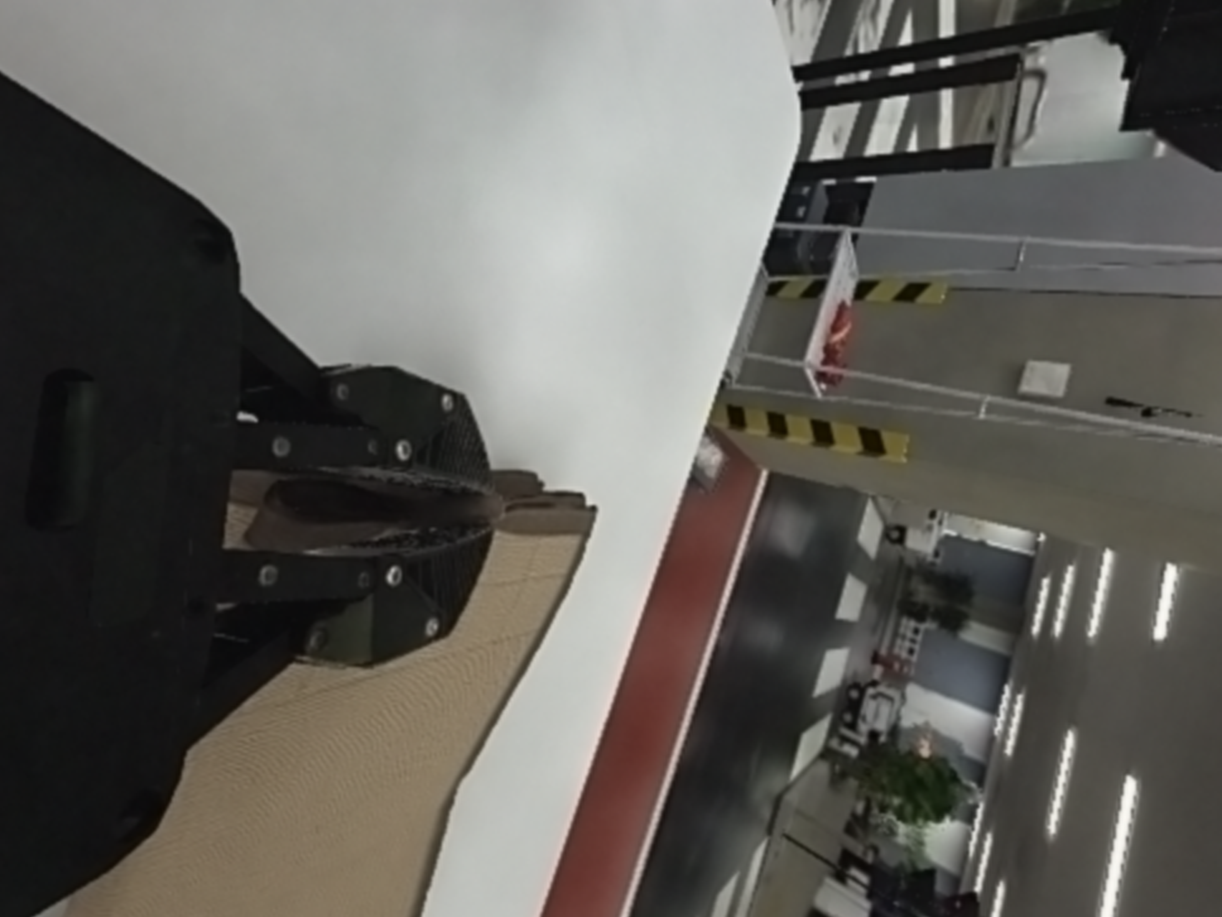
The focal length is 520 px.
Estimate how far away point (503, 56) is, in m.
0.263
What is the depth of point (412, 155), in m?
0.236
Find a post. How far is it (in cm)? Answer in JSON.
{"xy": [821, 170], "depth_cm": 180.5}
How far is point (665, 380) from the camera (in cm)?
44.9
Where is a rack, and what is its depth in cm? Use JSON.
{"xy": [836, 286], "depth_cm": 188.1}
